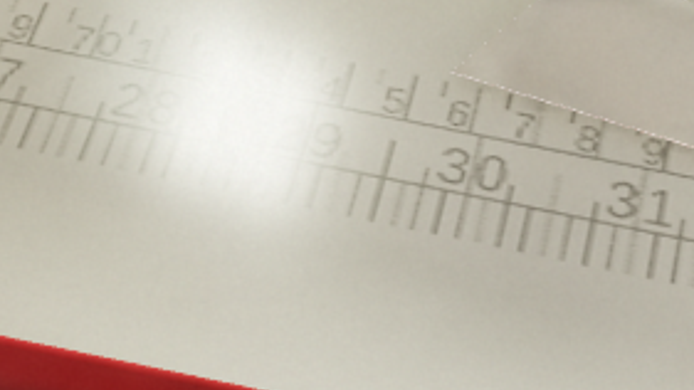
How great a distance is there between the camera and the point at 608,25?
0.749 ft

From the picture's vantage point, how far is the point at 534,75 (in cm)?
22.5

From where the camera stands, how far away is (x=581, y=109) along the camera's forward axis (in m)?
0.221

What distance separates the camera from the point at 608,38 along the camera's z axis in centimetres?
22.7
